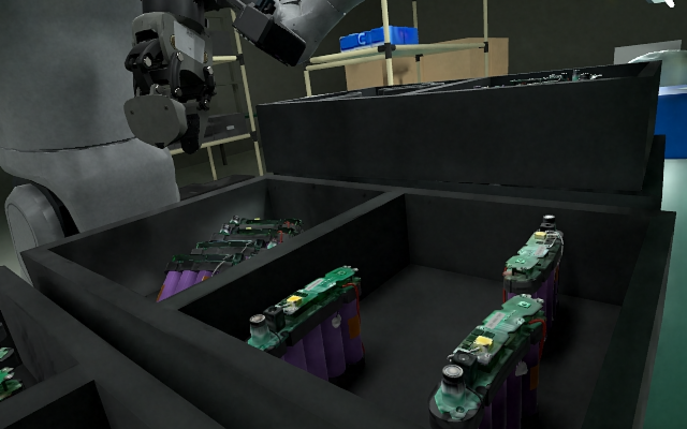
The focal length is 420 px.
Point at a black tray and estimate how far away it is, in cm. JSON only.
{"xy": [549, 151], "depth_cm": 46.8}
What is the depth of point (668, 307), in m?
0.43
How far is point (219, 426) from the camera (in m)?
0.19
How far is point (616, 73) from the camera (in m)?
0.69
